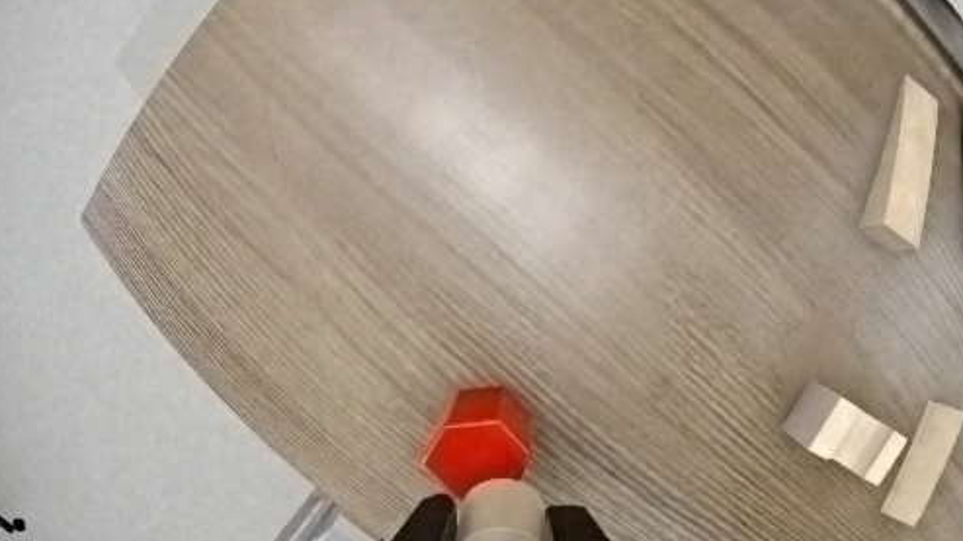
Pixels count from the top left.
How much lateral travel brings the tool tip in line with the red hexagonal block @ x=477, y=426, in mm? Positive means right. -10
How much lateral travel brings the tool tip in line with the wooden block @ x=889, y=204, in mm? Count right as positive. 182
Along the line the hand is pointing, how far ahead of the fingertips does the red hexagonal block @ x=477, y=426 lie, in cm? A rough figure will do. 3
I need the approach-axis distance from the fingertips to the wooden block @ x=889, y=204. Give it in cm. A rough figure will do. 6
